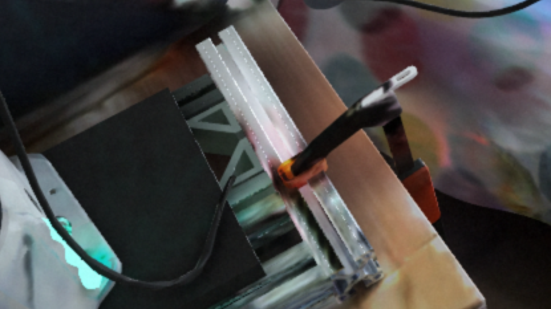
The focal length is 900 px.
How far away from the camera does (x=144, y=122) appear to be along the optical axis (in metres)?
0.72

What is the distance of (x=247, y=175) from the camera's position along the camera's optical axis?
67.5 centimetres

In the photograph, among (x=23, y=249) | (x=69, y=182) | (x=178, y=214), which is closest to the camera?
(x=23, y=249)

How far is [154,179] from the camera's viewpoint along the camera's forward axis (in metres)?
0.68

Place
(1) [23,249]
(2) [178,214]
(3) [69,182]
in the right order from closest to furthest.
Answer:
(1) [23,249], (2) [178,214], (3) [69,182]

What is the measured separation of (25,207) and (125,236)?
0.307 ft

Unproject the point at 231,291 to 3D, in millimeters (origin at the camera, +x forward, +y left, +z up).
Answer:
(609, 29, -92)

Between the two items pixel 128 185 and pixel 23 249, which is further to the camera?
pixel 128 185

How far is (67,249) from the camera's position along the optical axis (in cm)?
58.6

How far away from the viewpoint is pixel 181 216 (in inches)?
25.46

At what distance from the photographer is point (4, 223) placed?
1.814 feet

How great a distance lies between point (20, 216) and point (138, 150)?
0.15m

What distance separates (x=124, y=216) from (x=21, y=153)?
11.8 centimetres

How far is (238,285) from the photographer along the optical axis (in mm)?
609

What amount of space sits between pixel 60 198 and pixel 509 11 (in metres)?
0.35

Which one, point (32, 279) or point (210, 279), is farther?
point (210, 279)

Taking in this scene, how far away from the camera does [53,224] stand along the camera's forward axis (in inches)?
22.08

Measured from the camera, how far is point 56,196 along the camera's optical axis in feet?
2.24

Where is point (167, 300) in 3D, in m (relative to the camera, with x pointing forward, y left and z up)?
(0.605, 0.071, -0.097)

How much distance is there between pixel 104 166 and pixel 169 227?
91mm

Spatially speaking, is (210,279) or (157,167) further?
(157,167)

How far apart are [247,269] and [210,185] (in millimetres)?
83

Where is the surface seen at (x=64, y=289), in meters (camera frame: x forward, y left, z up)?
(0.587, 0.135, -0.087)
